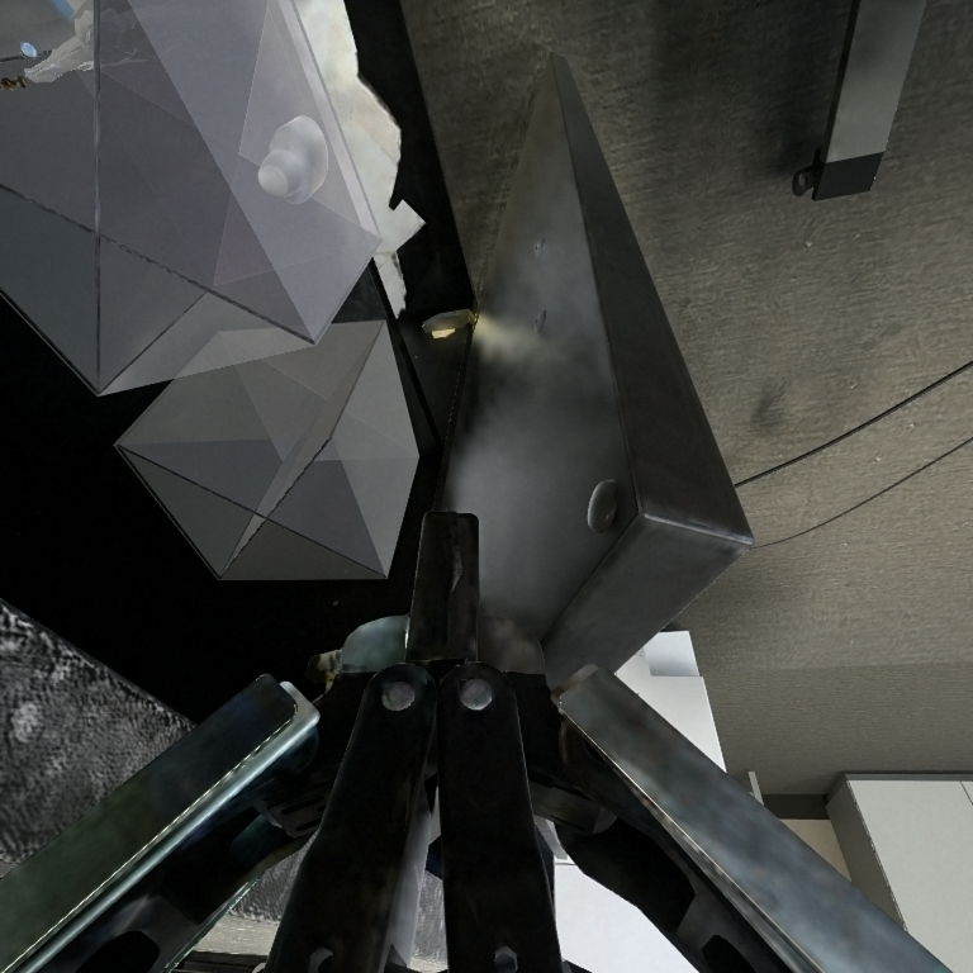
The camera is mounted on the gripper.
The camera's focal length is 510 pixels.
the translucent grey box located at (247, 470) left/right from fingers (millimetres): 174 left
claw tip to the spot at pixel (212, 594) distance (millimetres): 418
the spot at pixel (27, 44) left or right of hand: left
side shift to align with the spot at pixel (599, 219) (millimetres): 46 right
